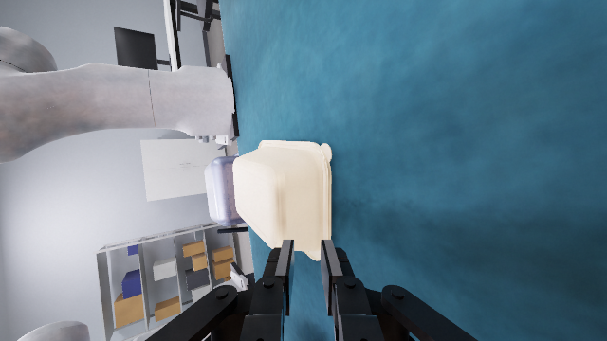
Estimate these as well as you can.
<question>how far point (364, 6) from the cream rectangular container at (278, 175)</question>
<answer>145 millimetres</answer>
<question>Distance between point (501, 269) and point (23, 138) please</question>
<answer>514 millimetres</answer>
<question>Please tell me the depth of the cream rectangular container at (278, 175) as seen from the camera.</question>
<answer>194 millimetres</answer>
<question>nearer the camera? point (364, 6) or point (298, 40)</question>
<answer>point (364, 6)</answer>
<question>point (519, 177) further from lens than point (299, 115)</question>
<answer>no</answer>
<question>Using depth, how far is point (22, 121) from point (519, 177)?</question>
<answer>507 millimetres</answer>
